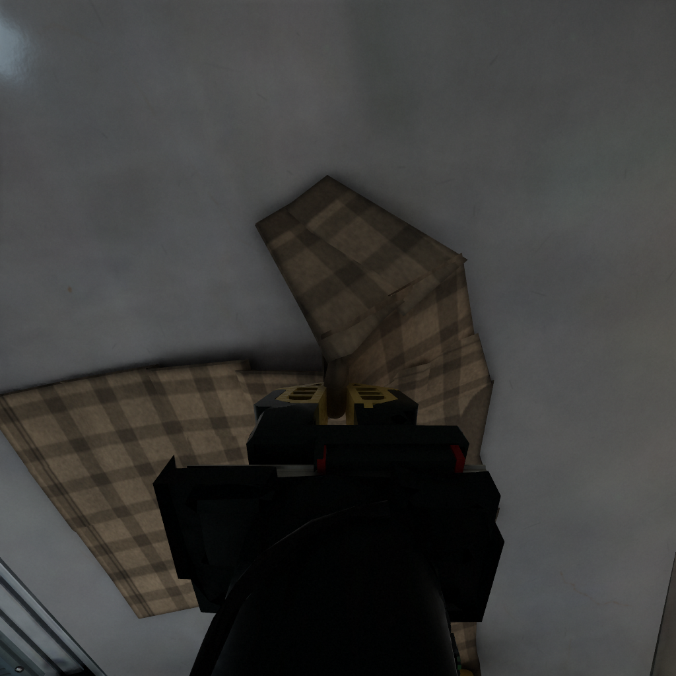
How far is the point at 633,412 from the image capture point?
30.9 centimetres

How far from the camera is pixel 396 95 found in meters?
0.207

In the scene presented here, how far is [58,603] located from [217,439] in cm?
28.7

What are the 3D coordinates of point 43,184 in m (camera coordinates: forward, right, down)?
(0.211, -0.194, -0.101)

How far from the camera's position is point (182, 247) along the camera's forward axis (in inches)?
9.06

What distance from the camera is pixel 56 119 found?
0.200 m

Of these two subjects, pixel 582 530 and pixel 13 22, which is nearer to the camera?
pixel 13 22

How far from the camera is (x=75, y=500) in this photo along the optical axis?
295mm

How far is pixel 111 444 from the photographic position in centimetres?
27.7

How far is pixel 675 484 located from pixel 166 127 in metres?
0.577

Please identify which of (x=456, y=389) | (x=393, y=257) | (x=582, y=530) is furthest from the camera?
(x=582, y=530)

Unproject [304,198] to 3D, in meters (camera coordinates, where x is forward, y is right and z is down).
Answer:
(0.212, -0.023, -0.093)

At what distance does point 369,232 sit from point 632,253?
0.224m

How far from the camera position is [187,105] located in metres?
0.202

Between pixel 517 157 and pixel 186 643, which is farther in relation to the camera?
pixel 186 643

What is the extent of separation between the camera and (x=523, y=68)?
0.206 metres

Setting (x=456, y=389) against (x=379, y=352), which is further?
(x=456, y=389)

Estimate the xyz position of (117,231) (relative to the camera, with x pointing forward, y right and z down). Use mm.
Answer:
(224, -155, -75)

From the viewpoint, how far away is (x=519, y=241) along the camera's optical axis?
0.245 m

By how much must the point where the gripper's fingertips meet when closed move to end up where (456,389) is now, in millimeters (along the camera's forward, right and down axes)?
(80, 101, 11)

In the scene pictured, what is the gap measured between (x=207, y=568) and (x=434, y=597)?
2.93 inches

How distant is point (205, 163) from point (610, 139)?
11.07 inches

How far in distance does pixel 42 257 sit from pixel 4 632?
0.447 meters

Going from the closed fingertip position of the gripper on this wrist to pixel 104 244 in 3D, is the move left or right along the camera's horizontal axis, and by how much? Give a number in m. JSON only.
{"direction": "left", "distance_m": 0.165}

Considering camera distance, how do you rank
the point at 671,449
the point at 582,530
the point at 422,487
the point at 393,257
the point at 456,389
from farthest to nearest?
the point at 582,530, the point at 671,449, the point at 456,389, the point at 393,257, the point at 422,487

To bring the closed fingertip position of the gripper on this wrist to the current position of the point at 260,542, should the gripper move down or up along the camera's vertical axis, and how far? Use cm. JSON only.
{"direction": "down", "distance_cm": 2.0}

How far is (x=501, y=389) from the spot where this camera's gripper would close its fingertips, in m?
0.180
